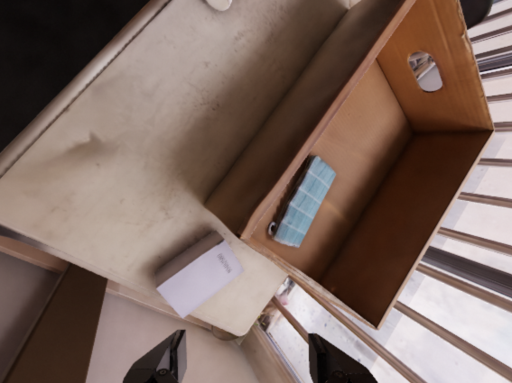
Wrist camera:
1. Left or right of the gripper: the small white carton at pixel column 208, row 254?
Looks like left.
2. In which lateral direction, left or right, does the brown cardboard box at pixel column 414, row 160 sit relative to the gripper?
right
3. Shift needed to aim at the blue checked folded cloth at pixel column 306, row 185, excluding any forward motion?
Shift 9.2cm to the right and 13.2cm up.
